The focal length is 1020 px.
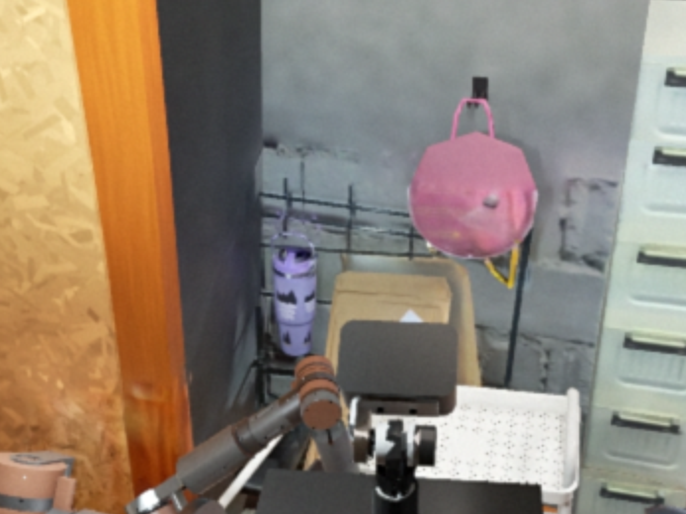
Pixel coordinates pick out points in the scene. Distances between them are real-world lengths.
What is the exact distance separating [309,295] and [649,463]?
81.3 cm

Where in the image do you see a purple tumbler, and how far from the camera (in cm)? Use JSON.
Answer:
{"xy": [293, 333], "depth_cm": 211.6}

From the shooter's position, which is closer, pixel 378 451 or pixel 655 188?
pixel 378 451

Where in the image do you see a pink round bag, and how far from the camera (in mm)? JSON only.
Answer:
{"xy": [457, 188], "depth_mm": 1866}

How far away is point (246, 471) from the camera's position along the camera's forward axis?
5.777 feet

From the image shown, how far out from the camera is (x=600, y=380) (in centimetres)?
210.7

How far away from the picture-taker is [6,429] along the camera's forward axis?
177.4 centimetres

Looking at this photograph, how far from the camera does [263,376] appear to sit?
2285 mm

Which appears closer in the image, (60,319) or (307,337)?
(60,319)

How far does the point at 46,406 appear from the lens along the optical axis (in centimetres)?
172.7

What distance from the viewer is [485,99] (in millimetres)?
1783

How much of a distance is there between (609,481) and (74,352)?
1.21m

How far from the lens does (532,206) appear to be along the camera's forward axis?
185.1cm

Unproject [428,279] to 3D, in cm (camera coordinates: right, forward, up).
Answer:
(17.0, 203.7, -4.5)

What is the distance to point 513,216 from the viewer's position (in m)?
1.86

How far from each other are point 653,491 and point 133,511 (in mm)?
1225

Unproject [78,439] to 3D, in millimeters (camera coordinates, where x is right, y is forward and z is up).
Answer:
(-445, 1750, -307)

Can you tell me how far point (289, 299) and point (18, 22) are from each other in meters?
0.87
